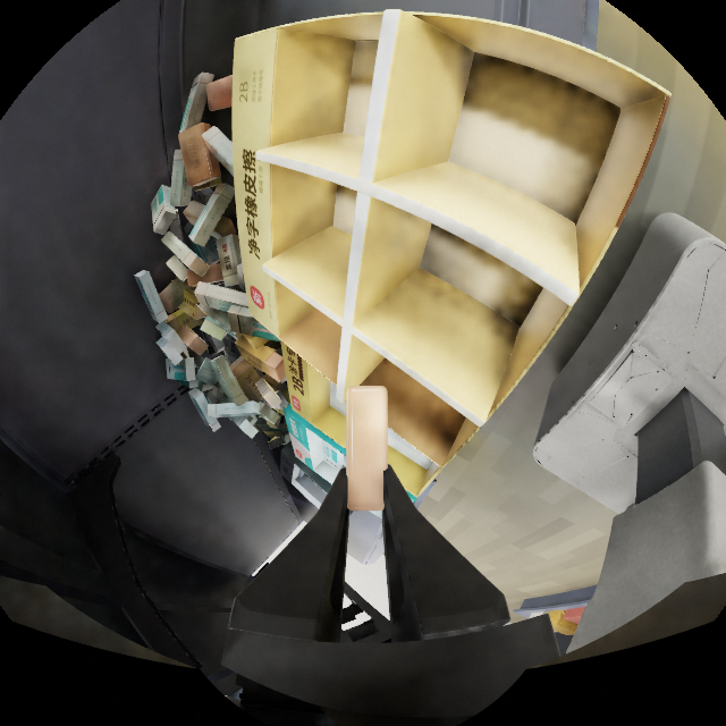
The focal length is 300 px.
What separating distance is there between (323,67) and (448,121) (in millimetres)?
63

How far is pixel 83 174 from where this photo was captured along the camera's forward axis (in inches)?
5.61

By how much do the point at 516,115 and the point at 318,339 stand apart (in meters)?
0.161

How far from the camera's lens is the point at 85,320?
0.210 metres

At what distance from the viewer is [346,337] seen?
0.125m

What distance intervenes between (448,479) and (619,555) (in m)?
1.030

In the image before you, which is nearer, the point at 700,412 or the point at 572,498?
the point at 700,412

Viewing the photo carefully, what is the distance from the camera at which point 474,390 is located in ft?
0.345

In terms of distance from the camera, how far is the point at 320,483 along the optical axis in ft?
1.382

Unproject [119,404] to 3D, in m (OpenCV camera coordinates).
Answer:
(-0.298, 0.051, 0.282)

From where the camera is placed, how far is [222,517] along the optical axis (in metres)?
0.580

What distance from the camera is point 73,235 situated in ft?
0.537

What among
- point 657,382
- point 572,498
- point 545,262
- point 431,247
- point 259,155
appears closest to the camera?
point 545,262

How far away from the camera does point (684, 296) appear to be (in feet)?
0.662

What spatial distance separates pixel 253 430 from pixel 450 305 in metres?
0.265

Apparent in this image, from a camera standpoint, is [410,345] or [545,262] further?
[410,345]

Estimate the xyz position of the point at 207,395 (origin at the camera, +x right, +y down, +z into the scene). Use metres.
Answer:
(-0.198, 0.041, 0.345)
